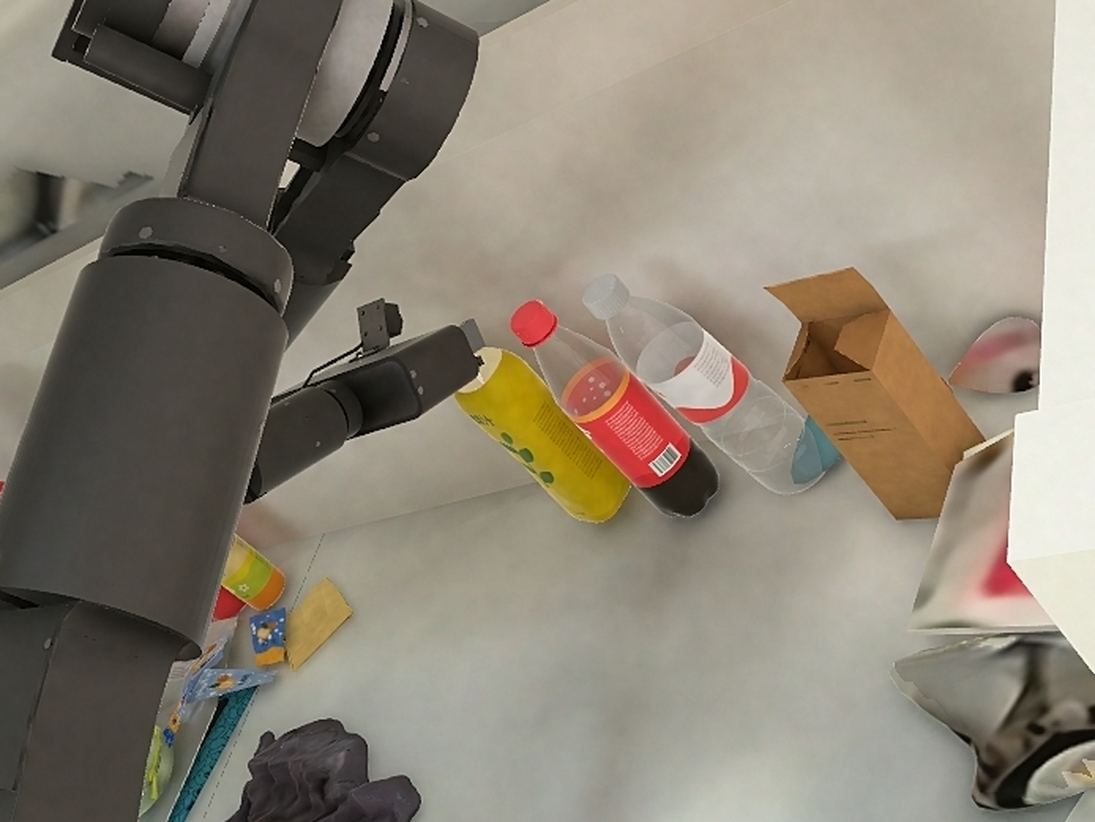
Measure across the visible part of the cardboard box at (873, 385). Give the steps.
Physical size ≈ 8.2 cm
Endpoints: (818, 427), (921, 350)
Apparent size = sqrt((921 - 818)^2 + (427 - 350)^2) = 129 px
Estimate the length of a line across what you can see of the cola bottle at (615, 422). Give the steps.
Physical size ≈ 5.7 cm
Endpoints: (594, 443), (649, 392)
Apparent size = sqrt((649 - 594)^2 + (443 - 392)^2) = 75 px
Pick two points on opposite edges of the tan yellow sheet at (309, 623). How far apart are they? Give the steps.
Physical size ≈ 7.6 cm
Endpoints: (285, 648), (340, 593)
Apparent size = sqrt((340 - 285)^2 + (648 - 593)^2) = 78 px
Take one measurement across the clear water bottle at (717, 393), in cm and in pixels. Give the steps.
Physical size ≈ 5.6 cm
Endpoints: (693, 422), (743, 364)
Apparent size = sqrt((743 - 693)^2 + (422 - 364)^2) = 77 px
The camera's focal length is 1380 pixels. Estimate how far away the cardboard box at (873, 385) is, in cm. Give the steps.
Distance from the camera = focal length * physical size / apparent size = 1380 * 8.2 / 129 = 87.7 cm
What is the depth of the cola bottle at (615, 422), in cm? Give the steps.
Distance from the camera = focal length * physical size / apparent size = 1380 * 5.7 / 75 = 104.9 cm
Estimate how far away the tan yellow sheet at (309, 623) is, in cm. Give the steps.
Distance from the camera = focal length * physical size / apparent size = 1380 * 7.6 / 78 = 134.5 cm
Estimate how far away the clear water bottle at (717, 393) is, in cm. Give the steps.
Distance from the camera = focal length * physical size / apparent size = 1380 * 5.6 / 77 = 100.4 cm
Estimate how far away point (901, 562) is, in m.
0.934
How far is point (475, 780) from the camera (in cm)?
106.1
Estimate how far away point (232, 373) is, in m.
0.488
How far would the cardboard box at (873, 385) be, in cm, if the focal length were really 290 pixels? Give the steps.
Distance from the camera = focal length * physical size / apparent size = 290 * 8.2 / 129 = 18.4 cm
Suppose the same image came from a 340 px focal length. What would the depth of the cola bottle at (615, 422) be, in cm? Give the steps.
Distance from the camera = focal length * physical size / apparent size = 340 * 5.7 / 75 = 25.8 cm
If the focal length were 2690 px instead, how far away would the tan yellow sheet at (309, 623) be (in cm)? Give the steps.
Distance from the camera = focal length * physical size / apparent size = 2690 * 7.6 / 78 = 262.1 cm
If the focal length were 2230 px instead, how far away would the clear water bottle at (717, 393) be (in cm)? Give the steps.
Distance from the camera = focal length * physical size / apparent size = 2230 * 5.6 / 77 = 162.2 cm
